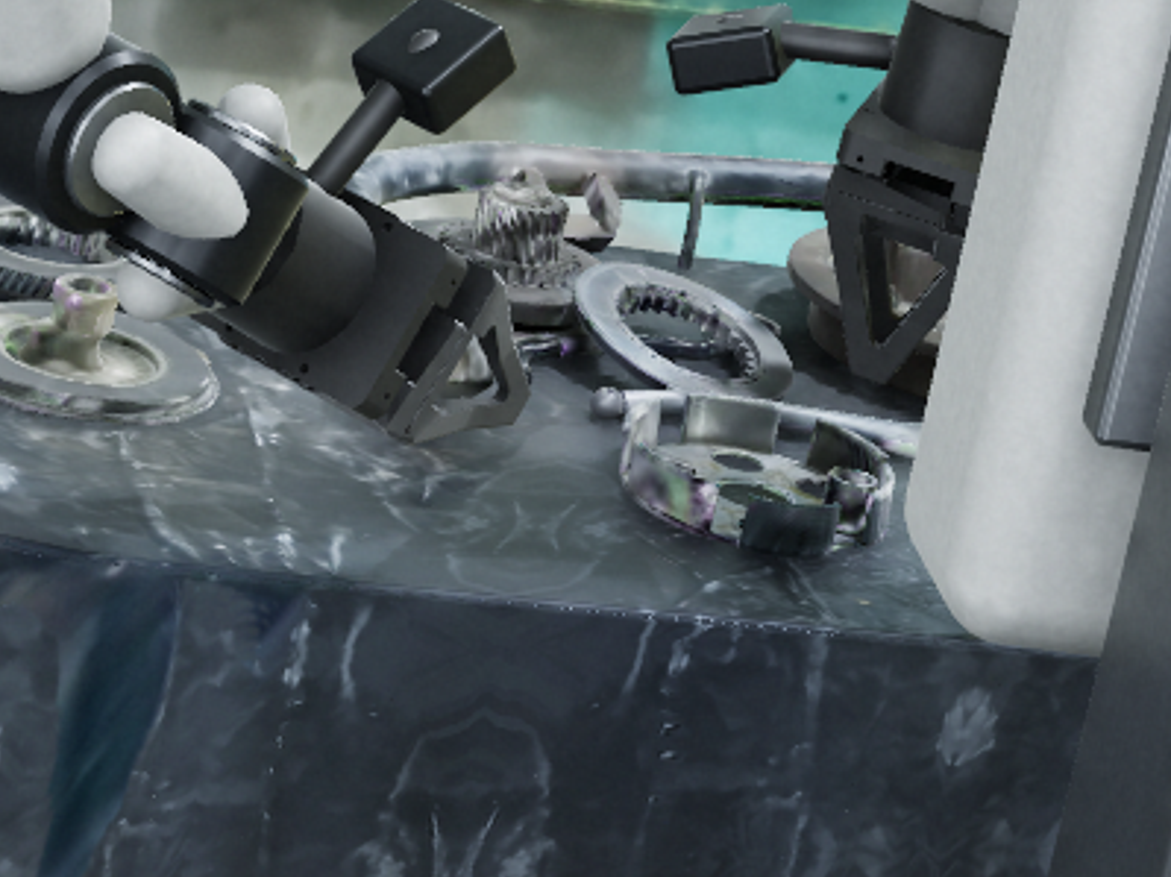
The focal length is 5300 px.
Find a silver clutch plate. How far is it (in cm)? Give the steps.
Position in the image: (655, 479)
Endpoints: (622, 450), (888, 503)
Size in the image = sqrt((888 - 622)**2 + (503 - 450)**2) = 271 px
Actual size ~ 10.7 cm
Depth = focal length * actual size / size in the image = 5300 * 10.7 / 271 = 209.3 cm
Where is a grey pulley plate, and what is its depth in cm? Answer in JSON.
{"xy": [33, 359], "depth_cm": 204.3}
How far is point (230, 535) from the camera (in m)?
1.92
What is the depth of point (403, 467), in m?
2.02
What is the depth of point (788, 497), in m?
2.06
